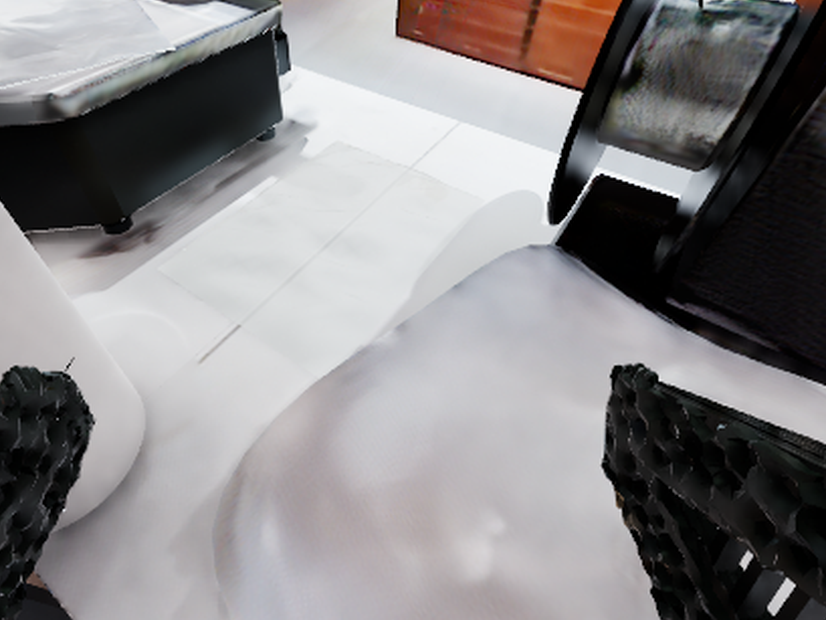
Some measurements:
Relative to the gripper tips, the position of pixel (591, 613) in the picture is lower.
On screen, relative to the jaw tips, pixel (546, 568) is lower.
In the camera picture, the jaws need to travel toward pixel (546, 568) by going down.
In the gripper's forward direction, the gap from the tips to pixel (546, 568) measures 0.071 m.
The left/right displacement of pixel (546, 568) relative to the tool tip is 0.092 m to the right.
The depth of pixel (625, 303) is 0.324 m.
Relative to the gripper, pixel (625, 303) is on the right.
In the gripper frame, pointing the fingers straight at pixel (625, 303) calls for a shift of 0.188 m to the right and 0.105 m down.
